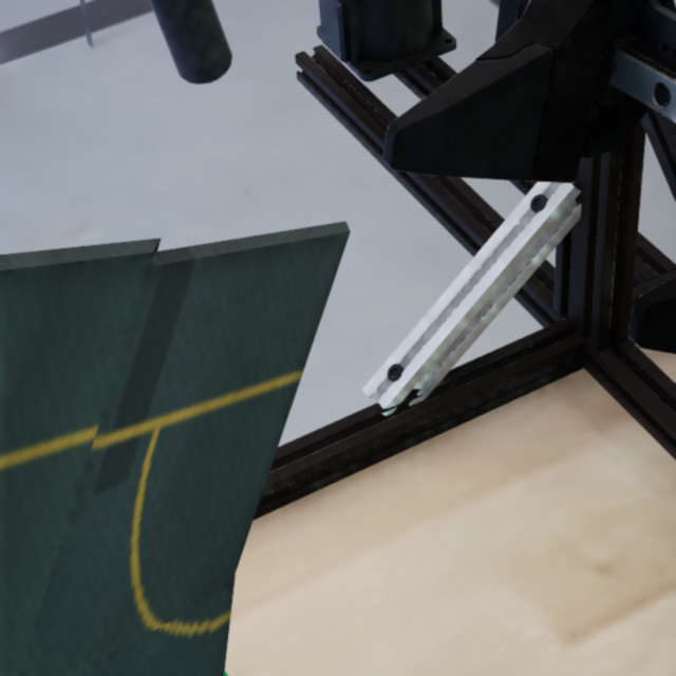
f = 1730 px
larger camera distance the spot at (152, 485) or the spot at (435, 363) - The spot at (435, 363)
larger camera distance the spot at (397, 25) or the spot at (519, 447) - The spot at (397, 25)
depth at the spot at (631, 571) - 31.3 inches
